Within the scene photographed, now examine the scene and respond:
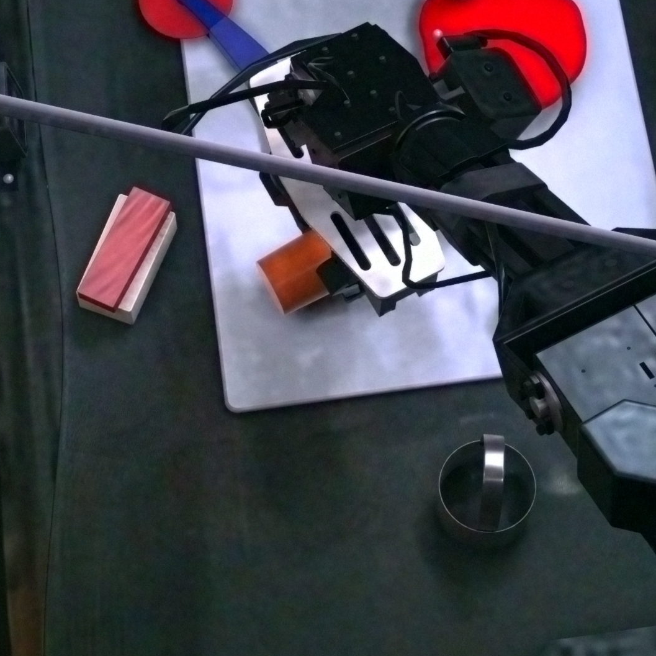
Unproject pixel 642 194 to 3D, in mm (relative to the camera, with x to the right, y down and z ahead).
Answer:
(191, -81, 1382)

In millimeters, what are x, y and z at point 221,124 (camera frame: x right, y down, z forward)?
(-65, -125, 1399)

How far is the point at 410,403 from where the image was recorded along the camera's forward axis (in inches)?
52.66

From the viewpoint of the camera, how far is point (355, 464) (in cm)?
132.3

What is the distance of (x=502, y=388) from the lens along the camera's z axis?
1.341m

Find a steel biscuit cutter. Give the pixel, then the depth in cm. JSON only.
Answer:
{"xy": [489, 453], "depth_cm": 124.9}

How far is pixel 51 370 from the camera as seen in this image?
134.6 cm

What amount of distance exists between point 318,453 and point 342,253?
0.518 ft

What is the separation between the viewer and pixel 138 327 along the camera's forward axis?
135.5cm

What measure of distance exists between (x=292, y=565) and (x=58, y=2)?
39.7 cm

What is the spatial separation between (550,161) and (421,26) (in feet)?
0.374

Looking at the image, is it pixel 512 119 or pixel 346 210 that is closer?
pixel 346 210

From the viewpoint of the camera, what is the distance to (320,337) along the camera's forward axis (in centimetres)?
134.7

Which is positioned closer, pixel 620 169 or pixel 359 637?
pixel 359 637

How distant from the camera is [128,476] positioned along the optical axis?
1.320 meters

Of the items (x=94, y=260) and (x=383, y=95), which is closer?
(x=383, y=95)

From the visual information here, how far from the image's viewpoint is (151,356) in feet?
4.423

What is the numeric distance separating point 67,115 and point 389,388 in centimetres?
115.0
